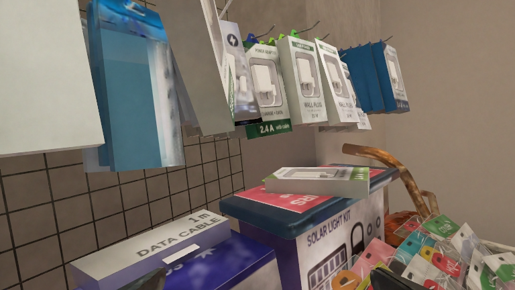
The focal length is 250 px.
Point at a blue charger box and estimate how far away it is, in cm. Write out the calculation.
Pixel: (386, 76)
Edge pixels: (380, 39), (398, 114)
Apparent size = √((398 − 380)² + (114 − 39)²) = 77 px
Physical size ≈ 19.7 cm
Distance = focal length × physical size ÷ apparent size = 250 × 19.7 ÷ 77 = 64.0 cm
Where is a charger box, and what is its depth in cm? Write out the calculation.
Pixel: (324, 176)
Edge pixels: (265, 183), (369, 183)
Apparent size = 369 − 265 = 104 px
Physical size ≈ 16.2 cm
Distance = focal length × physical size ÷ apparent size = 250 × 16.2 ÷ 104 = 38.9 cm
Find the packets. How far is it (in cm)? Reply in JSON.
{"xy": [460, 239], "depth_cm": 41.2}
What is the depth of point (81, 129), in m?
0.232
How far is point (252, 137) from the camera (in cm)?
42.4
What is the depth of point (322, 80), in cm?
54.9
